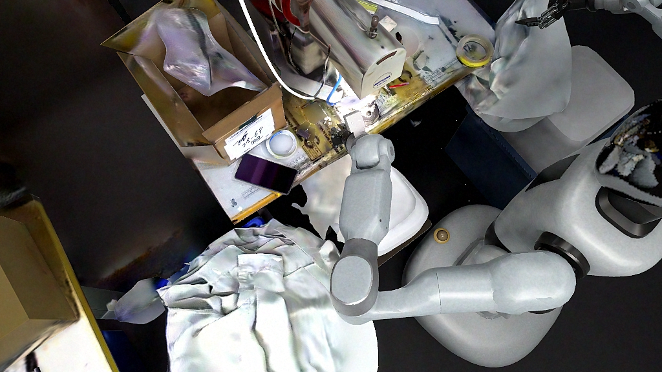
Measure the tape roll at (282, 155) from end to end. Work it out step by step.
True span ≈ 9.0 cm
Edges: (266, 144), (296, 144)
Apparent span = 296 − 266 = 30 px
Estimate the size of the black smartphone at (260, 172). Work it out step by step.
True span ≈ 16.9 cm
Edges: (238, 165), (293, 183)
Apparent span = √((293 − 238)² + (183 − 165)²) = 58 px
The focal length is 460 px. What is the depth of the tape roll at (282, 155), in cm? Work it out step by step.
Distance = focal length × true span ÷ apparent span = 460 × 9.0 ÷ 30 = 138.0 cm
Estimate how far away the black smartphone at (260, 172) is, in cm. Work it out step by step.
Distance = focal length × true span ÷ apparent span = 460 × 16.9 ÷ 58 = 134.0 cm
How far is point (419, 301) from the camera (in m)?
0.857
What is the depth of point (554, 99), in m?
1.466
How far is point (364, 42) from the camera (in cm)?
104.6
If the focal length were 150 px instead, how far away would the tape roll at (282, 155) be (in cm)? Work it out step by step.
Distance = focal length × true span ÷ apparent span = 150 × 9.0 ÷ 30 = 45.0 cm
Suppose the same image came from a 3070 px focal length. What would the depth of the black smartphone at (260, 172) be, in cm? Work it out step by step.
Distance = focal length × true span ÷ apparent span = 3070 × 16.9 ÷ 58 = 894.5 cm
